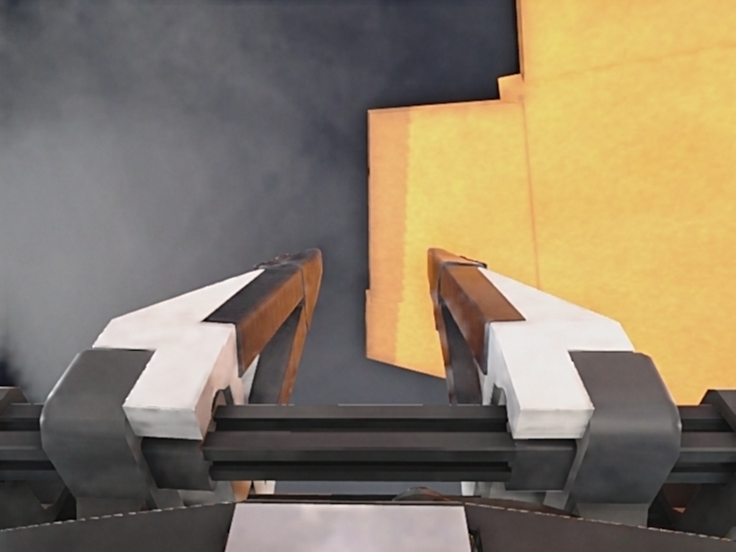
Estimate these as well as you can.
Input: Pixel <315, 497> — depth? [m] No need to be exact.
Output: approx. 0.11 m
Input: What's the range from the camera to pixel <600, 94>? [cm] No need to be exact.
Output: approx. 15 cm
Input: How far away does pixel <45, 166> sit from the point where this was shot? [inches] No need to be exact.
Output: approx. 9 in
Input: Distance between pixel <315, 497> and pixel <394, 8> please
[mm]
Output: approx. 149 mm
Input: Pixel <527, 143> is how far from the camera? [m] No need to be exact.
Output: approx. 0.16 m
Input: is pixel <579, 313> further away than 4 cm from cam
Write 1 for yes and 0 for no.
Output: 1
